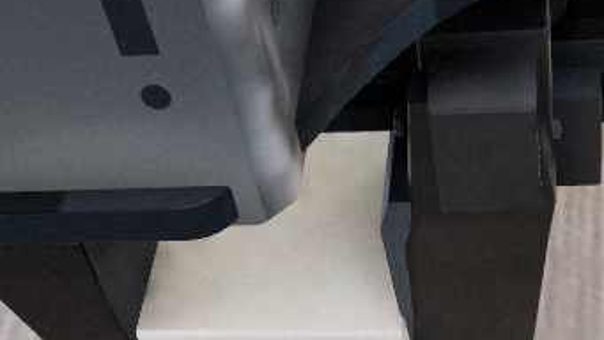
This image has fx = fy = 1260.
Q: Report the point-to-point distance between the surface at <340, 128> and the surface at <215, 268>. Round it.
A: 3 cm.
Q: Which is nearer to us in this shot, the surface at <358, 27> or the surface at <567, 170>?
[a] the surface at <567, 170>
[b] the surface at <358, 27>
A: b
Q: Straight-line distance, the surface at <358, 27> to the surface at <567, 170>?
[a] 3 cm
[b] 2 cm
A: a
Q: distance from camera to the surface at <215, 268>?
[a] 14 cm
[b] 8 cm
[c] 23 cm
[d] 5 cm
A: a
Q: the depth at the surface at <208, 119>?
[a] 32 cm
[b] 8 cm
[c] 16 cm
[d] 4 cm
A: b
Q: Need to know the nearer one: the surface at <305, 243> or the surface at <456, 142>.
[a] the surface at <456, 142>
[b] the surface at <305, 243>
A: a
